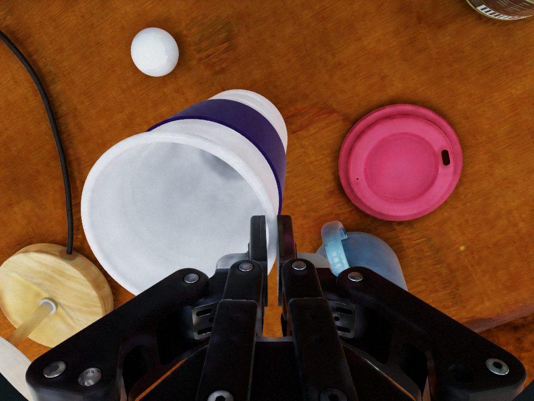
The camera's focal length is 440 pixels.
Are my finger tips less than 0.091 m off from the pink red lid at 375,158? no
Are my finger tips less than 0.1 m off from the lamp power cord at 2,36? no
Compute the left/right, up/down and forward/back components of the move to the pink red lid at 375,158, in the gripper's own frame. 0.084 m right, 0.023 m down, 0.155 m forward
